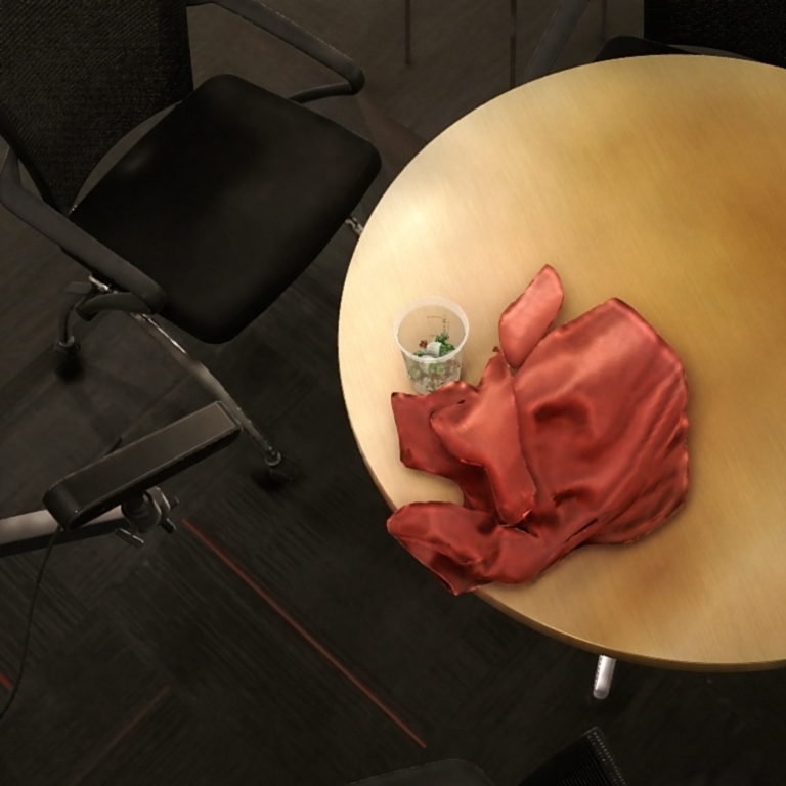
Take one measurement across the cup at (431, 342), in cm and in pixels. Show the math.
Real size ≈ 8.7 cm
Endpoints: (402, 354), (468, 329)
Size in pixels = √((468 − 402)² + (354 − 329)²) = 71 px
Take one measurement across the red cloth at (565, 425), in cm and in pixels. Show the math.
Real size ≈ 41.9 cm
Endpoints: (412, 554), (667, 341)
Size in pixels = √((667 − 412)² + (554 − 341)²) = 332 px
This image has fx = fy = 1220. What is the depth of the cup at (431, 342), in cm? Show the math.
Distance from the camera = focal length × real size ÷ size in pixels = 1220 × 8.7 ÷ 71 = 149.5 cm
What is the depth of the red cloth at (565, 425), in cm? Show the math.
Distance from the camera = focal length × real size ÷ size in pixels = 1220 × 41.9 ÷ 332 = 154.0 cm
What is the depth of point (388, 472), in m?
1.520
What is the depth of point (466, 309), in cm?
162.9
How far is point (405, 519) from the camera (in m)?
1.455
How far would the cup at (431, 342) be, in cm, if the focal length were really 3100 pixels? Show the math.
Distance from the camera = focal length × real size ÷ size in pixels = 3100 × 8.7 ÷ 71 = 379.9 cm
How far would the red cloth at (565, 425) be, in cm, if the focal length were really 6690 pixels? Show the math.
Distance from the camera = focal length × real size ÷ size in pixels = 6690 × 41.9 ÷ 332 = 844.3 cm
